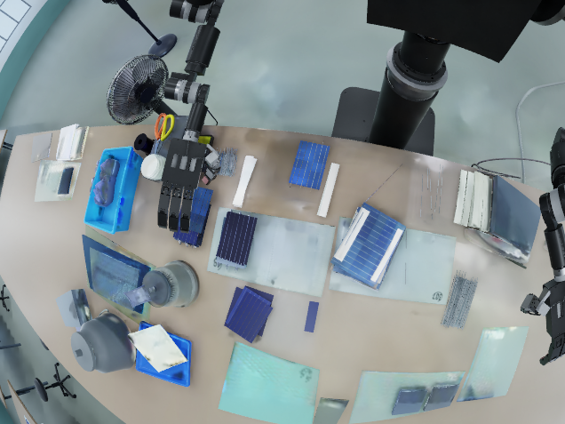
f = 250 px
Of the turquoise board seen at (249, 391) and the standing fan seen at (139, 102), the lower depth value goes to the turquoise board.
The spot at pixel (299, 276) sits 77 centimeters from the camera.
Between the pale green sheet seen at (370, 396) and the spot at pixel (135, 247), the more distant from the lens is the spot at pixel (135, 247).
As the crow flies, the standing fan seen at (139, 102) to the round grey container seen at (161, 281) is 83 centimeters.
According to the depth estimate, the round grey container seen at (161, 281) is 71 centimeters from the camera.
